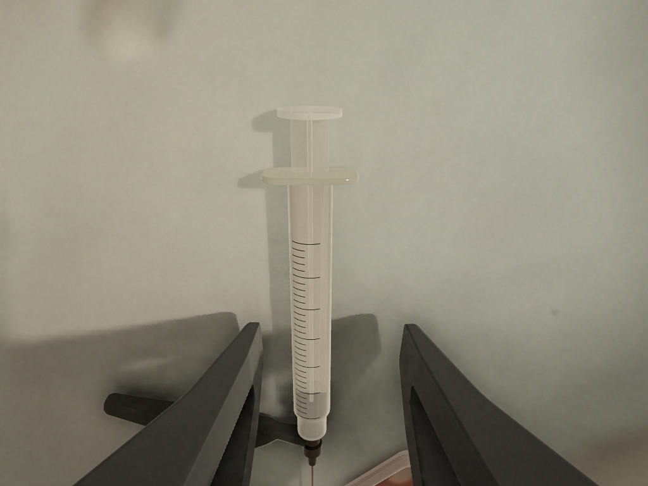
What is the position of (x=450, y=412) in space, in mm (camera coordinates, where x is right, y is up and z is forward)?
(21, -28, 73)

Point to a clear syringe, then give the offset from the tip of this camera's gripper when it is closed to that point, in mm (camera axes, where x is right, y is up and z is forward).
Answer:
(305,126), offset (-6, 50, -18)

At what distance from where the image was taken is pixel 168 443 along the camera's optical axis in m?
0.063

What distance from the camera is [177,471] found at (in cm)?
5.8

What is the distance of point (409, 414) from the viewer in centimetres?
10.2

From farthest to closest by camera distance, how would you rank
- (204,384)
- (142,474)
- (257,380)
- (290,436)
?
1. (290,436)
2. (257,380)
3. (204,384)
4. (142,474)

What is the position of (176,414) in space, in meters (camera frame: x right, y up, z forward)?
(-0.023, -0.027, 0.070)

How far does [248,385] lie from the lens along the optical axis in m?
0.093

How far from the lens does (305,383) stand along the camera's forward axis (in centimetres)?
11.7

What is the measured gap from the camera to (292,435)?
12.7 cm

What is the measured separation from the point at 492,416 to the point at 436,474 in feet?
0.099

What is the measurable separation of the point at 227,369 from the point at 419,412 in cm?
4.5

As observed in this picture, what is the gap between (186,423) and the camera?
6.8 centimetres

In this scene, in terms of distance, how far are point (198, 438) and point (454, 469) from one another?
4.1 centimetres

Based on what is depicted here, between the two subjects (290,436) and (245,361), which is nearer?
(245,361)

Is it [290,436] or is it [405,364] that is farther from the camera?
[290,436]

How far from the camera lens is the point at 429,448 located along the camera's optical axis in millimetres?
95

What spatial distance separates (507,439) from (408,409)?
0.040m
